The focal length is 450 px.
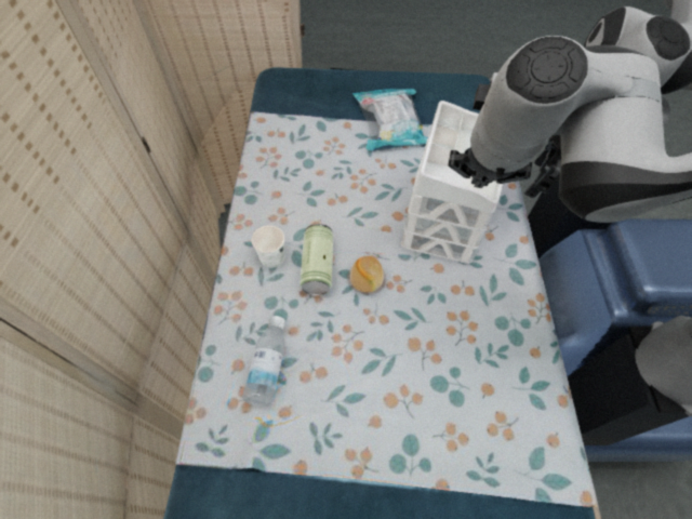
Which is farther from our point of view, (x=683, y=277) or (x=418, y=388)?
(x=683, y=277)

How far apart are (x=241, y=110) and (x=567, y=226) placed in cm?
114.1

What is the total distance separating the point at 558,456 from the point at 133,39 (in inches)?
52.36

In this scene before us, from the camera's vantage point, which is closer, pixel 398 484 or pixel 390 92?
pixel 398 484

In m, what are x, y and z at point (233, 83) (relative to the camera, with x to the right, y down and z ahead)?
(-0.382, -0.595, 1.514)

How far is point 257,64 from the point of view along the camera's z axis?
148.2 centimetres

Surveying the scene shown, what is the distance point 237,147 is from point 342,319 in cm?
106.3

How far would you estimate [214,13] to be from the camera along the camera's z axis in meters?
1.32

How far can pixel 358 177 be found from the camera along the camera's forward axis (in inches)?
44.73

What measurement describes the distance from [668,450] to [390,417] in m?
0.93

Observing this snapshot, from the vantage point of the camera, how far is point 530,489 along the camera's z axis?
76.1 cm

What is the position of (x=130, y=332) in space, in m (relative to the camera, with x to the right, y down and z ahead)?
(-0.512, 0.173, 1.061)

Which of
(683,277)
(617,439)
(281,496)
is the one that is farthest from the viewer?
(617,439)

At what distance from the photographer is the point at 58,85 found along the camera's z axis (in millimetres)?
754

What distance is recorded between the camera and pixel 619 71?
441 millimetres

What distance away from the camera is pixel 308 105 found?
4.211ft

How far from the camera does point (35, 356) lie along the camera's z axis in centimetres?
75.1
